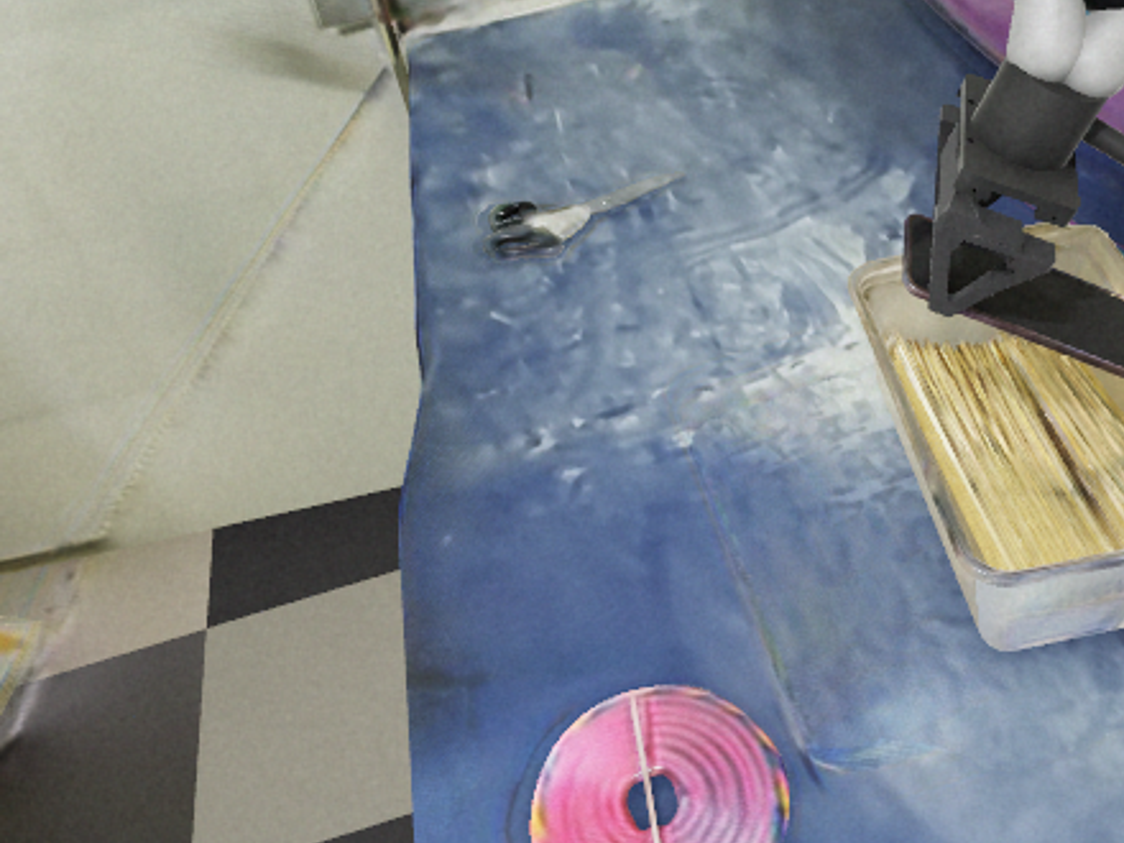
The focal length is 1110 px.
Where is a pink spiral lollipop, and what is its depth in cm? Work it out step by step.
Pixel: (591, 816)
Edges: (544, 767), (786, 767)
Size in pixels = 786 - 544 = 242 px
Physical size ~ 14.5 cm
Distance from the camera = focal length * physical size / size in pixels = 1110 * 14.5 / 242 = 66.5 cm
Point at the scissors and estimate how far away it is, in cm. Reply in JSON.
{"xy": [547, 238], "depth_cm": 105.9}
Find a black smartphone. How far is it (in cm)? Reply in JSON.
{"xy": [1051, 302], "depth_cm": 68.5}
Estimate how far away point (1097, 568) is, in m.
0.603
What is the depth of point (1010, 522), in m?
0.706
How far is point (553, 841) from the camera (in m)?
0.636
